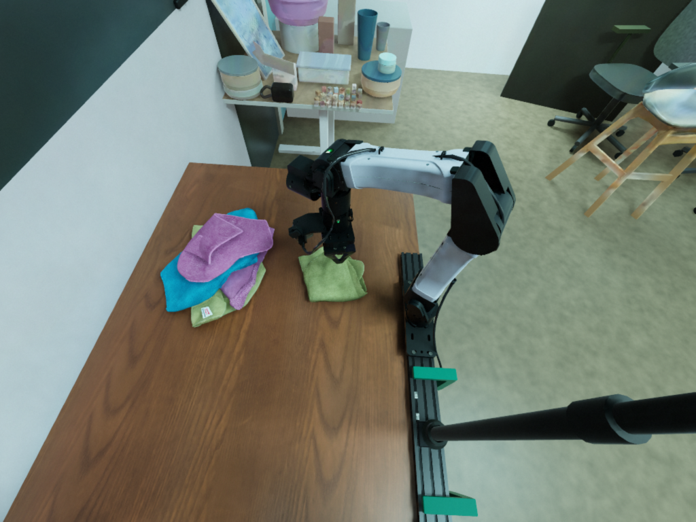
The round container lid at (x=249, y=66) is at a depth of 1222 mm.
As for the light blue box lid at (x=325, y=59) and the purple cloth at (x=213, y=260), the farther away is the light blue box lid.
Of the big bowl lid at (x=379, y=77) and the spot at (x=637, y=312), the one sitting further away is the spot at (x=637, y=312).
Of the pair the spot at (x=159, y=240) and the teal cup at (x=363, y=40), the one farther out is the teal cup at (x=363, y=40).
